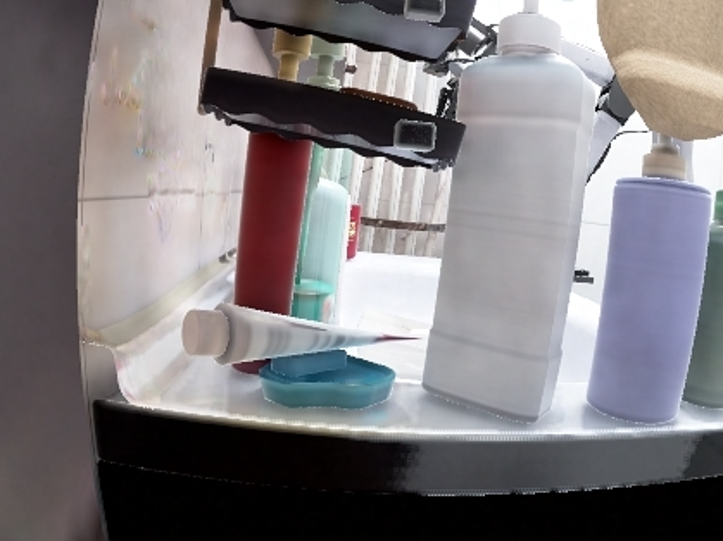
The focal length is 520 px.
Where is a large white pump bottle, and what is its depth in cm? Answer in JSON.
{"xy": [499, 183], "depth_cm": 29.5}
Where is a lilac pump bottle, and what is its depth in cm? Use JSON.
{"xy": [658, 352], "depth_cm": 28.8}
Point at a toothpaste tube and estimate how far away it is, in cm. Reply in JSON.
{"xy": [249, 331], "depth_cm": 27.5}
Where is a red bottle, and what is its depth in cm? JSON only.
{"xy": [280, 216], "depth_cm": 32.7}
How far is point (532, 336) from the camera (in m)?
0.291
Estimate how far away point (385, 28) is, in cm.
26.6
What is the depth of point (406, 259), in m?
1.030
